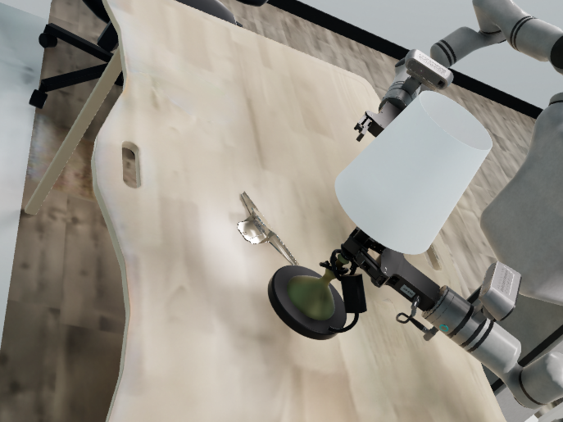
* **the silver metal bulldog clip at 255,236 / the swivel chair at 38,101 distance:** 145.0 cm
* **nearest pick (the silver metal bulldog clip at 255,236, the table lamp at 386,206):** the table lamp
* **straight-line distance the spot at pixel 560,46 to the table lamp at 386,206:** 61.9 cm
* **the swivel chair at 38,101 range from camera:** 242.9 cm
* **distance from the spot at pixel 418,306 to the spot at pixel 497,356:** 12.4 cm
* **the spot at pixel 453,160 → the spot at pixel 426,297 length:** 22.0 cm
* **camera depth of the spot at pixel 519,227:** 124.5 cm
